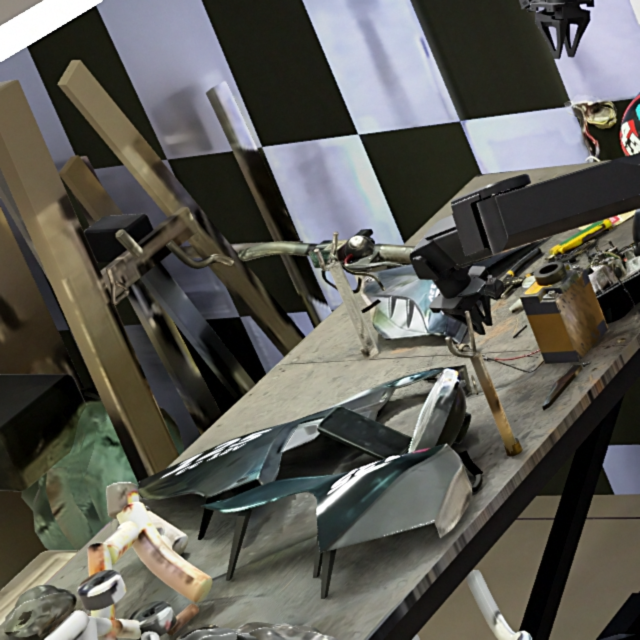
Q: In this picture, how far from the camera is the dark side panel @ (439, 480)? No need to be exact. Tell me briefly.
A: I'd say 4.1 m.
Q: From this vantage point, how far off is the yellow grey battery @ (571, 304)? No need to be exact. Tell me briefly.
A: Around 4.4 m.
Q: Roughly how far is the yellow grey battery @ (571, 304) from the whitish branching tubes @ (140, 532) in the actual scene? No need to be exact. Tell me briefly.
A: It comes to 0.8 m.
Q: What is the distance between the camera and point (511, 210)? No need to be exact. Tell me briefly.
A: Roughly 4.0 m from the viewpoint.
Q: Let me know how far beyond point (163, 482) point (335, 80) sits along the viewing direction. No need to be exact. Tell me briefly.
A: Roughly 1.5 m.
Q: Determine the distance from the dark side panel @ (439, 480) to point (191, 563). No need to be exact. Tell me briefly.
A: It comes to 0.5 m.
Q: Which lies at a shorter distance from the camera: point (250, 557) or point (452, 176)? Tell me briefly.
A: Point (250, 557), it seems.
